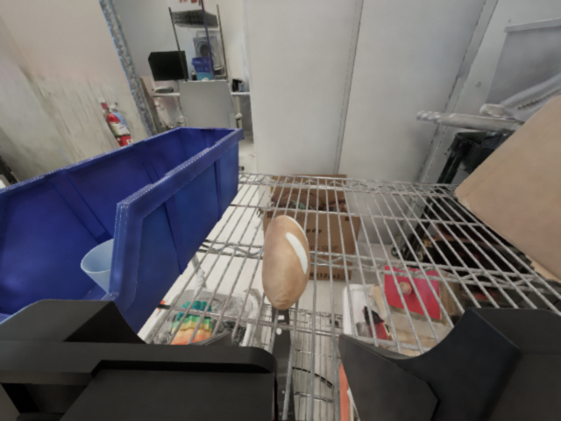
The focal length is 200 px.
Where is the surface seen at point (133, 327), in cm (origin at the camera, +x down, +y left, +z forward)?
(11.3, 14.1, 19.5)

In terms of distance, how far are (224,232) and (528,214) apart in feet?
4.66

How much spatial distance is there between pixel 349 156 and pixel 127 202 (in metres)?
1.08

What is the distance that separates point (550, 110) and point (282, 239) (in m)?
0.48

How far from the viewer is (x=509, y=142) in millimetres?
361

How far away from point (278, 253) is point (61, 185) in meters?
0.25

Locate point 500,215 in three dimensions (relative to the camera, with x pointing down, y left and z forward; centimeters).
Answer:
(0.8, -36.1, 33.3)

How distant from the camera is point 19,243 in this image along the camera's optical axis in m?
0.19

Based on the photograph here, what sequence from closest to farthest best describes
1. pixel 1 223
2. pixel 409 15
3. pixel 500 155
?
1. pixel 1 223
2. pixel 500 155
3. pixel 409 15

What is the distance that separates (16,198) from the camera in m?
0.19

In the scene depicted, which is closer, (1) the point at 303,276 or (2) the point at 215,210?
(1) the point at 303,276

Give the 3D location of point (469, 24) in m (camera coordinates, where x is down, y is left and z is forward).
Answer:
(-0.694, -0.707, 0.759)

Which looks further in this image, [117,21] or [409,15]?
[409,15]

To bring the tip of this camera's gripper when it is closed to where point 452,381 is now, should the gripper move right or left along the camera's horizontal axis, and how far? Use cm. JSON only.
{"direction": "right", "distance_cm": 4.0}

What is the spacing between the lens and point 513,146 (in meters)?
0.35

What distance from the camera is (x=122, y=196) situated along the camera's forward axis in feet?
0.94

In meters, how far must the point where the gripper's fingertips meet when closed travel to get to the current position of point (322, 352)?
0.85

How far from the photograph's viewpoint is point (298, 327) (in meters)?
0.21

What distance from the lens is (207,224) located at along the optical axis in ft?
1.03

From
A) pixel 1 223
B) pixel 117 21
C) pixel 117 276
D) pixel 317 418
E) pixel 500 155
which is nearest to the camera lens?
pixel 117 276

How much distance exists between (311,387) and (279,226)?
0.513 ft

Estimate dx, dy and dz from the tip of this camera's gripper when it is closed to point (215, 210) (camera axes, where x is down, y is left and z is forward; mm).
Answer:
(-90, 111, 194)

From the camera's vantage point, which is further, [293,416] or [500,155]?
[293,416]

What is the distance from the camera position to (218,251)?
0.34 metres

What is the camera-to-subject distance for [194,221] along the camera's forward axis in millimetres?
271

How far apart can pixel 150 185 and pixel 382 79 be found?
1058 mm

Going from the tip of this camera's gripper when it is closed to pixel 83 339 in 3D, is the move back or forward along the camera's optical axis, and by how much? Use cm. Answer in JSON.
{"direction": "back", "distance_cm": 10.0}
